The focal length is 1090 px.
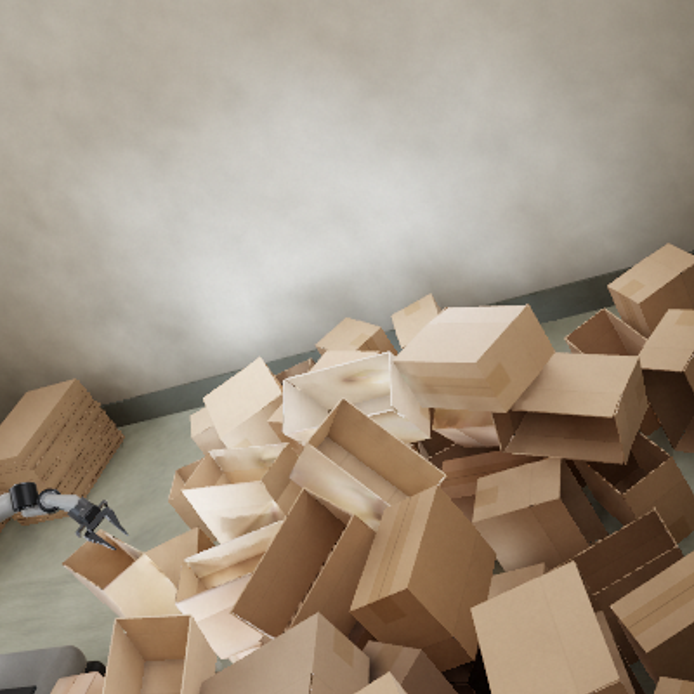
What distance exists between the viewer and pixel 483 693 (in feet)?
6.96

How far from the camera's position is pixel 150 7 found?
2860 mm

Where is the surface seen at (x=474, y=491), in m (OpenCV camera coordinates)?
(0.275, 0.312, 2.346)

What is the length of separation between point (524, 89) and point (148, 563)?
4.807ft

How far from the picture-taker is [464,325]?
7.339 ft

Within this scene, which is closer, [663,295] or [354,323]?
[663,295]

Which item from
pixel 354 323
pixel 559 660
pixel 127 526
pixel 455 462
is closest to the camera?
pixel 559 660

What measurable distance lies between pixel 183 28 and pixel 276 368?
3.805 feet

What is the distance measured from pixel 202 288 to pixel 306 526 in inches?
60.92

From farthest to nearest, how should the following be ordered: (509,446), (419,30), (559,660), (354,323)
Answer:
(354,323) → (419,30) → (509,446) → (559,660)

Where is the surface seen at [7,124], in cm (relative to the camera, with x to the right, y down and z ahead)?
(-99.9, -65.9, 326.8)

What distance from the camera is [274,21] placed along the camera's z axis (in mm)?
2770

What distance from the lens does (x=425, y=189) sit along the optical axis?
2.95 meters

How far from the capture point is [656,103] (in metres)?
2.58

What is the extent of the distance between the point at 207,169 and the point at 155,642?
5.278ft

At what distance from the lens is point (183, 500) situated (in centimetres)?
302.3

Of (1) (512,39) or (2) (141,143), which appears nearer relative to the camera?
(1) (512,39)

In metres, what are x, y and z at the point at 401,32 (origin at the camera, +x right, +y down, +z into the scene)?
(0.135, -0.779, 2.677)

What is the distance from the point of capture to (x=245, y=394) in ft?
9.27

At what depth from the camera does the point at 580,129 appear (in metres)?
2.69

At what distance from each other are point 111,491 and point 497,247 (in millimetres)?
1550

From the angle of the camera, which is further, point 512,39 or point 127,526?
point 127,526

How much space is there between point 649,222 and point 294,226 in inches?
40.01
